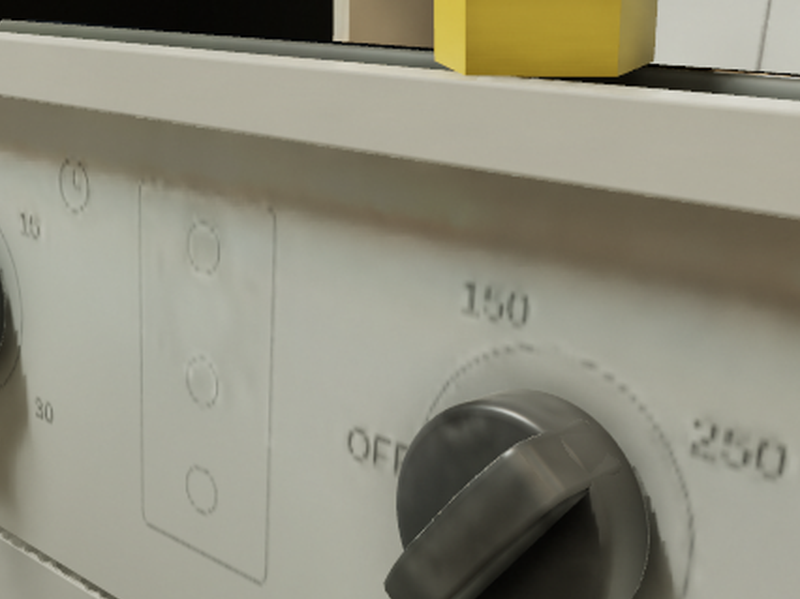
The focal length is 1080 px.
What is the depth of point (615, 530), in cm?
15.0
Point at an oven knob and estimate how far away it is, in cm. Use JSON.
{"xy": [496, 564], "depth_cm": 15.1}
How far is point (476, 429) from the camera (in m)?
0.159
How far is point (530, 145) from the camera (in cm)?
15.0
